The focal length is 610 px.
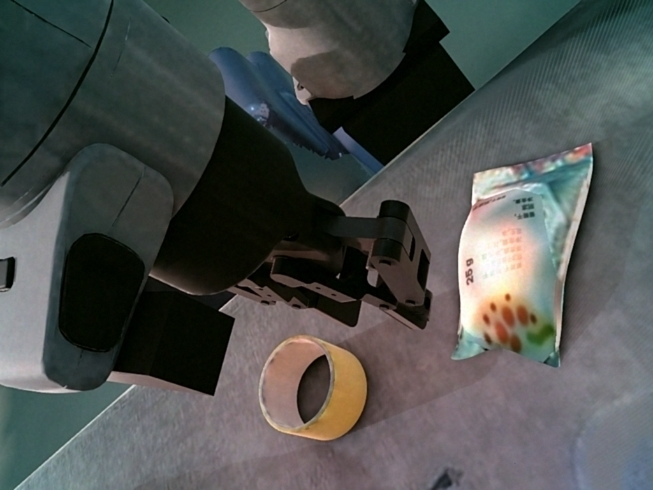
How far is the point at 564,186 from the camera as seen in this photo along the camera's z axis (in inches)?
18.96

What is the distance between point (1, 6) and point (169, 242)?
0.085 meters

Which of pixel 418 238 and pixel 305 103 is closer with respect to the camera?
pixel 418 238

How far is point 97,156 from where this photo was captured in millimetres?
166

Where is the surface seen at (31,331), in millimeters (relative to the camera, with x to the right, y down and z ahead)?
(-80, 24, 165)

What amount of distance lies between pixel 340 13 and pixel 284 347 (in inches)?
12.99

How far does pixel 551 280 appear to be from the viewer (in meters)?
0.462

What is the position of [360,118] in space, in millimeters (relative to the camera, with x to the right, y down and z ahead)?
(39, -143, 685)

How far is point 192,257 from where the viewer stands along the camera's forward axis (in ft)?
0.701

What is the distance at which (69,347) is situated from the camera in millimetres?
165

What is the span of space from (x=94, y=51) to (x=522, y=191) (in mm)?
408

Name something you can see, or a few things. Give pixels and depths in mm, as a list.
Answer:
- yellow tape roll [346,383]: 523 mm
- white snack bag [500,230]: 494 mm

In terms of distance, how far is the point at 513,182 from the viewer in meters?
0.525

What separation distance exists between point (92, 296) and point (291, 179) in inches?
3.55

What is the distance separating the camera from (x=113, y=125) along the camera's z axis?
6.63 inches

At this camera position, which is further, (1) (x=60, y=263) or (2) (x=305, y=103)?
(2) (x=305, y=103)

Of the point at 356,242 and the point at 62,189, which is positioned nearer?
the point at 62,189

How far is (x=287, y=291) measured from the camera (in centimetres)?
30.4
